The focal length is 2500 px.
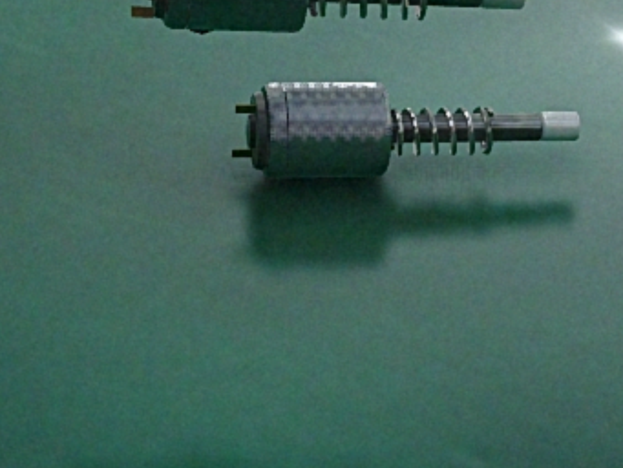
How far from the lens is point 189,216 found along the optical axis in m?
0.60

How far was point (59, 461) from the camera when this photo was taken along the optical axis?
492 mm

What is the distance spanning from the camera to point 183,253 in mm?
585

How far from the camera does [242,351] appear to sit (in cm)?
53.9

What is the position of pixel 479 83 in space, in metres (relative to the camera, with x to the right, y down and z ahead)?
(0.047, -0.042, 0.697)

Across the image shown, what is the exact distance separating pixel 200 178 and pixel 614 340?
5.03 inches

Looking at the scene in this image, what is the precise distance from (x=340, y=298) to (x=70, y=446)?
90 millimetres

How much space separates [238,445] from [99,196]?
130mm

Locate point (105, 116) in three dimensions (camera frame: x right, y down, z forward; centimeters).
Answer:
(-5.4, -3.1, 66.3)

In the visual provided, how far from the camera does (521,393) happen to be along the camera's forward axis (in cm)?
52.5

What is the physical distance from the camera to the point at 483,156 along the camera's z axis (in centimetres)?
64.7

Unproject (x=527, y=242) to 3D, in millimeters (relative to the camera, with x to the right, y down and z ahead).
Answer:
(52, 2, 597)

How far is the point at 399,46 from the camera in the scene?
0.72 metres

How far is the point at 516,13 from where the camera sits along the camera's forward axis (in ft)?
2.47

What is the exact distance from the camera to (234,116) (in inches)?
26.25
